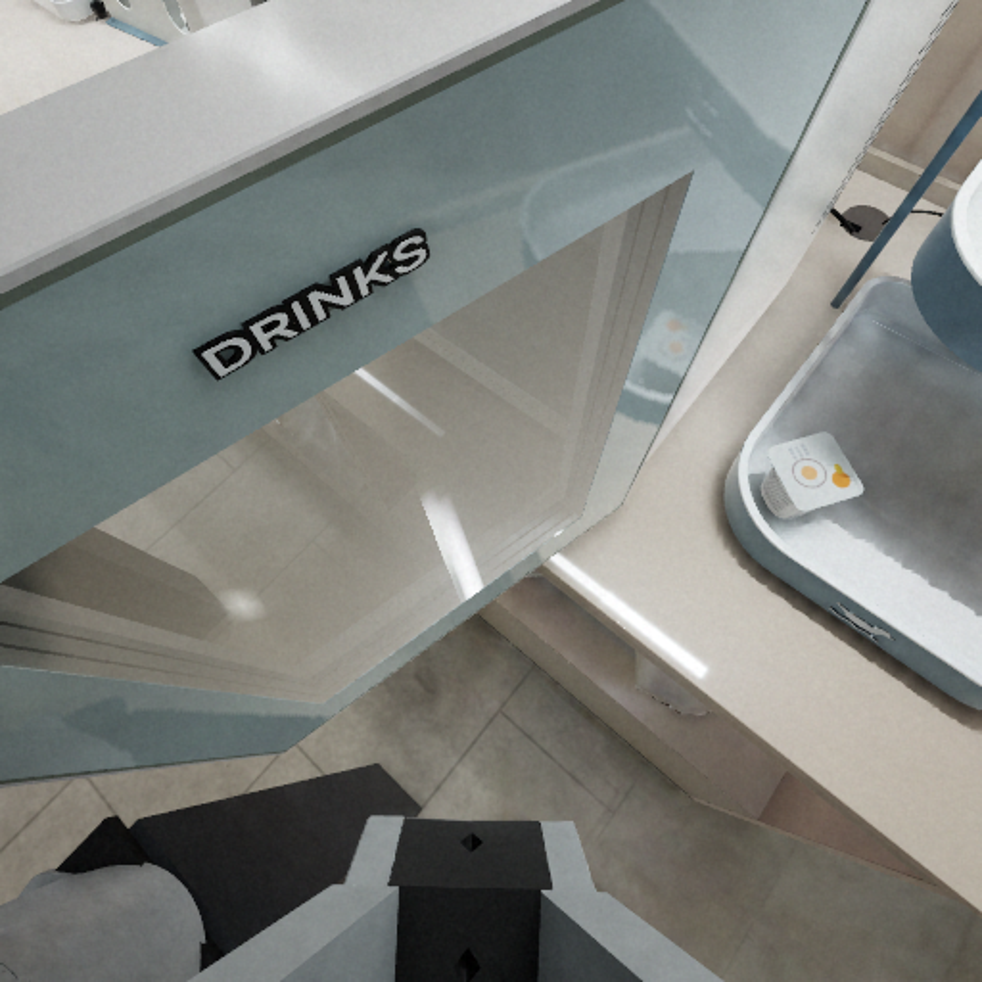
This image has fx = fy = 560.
### Determine the vertical component, in the gripper camera image, of the spot at 93,325's offset from the gripper's pointing line.
84 mm up

### From the wrist camera view, how far is the spot at 188,135 from the fingertips?
125 mm

### Is the gripper going to be short of the spot at 93,325 even after moving 25 mm in the direction it points?
no

### What's the lateral misalignment of the spot at 275,396 relative to the jaws?
50 mm to the left

